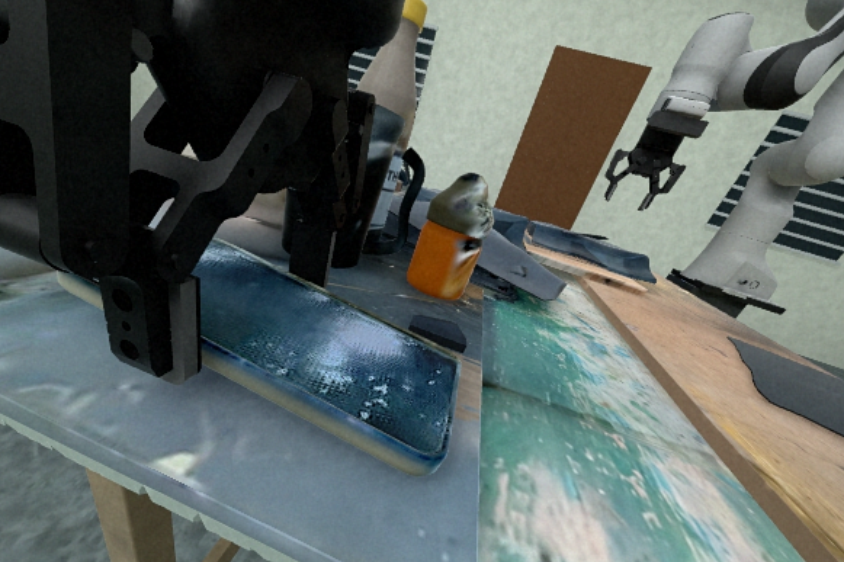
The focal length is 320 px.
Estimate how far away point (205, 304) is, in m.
0.13
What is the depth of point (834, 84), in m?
0.72
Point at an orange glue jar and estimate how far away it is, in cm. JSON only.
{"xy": [440, 275], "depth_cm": 26.2}
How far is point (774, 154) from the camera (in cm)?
79.3
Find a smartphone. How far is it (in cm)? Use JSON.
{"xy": [275, 343], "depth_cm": 12.3}
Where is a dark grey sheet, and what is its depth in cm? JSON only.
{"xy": [840, 407], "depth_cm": 30.2}
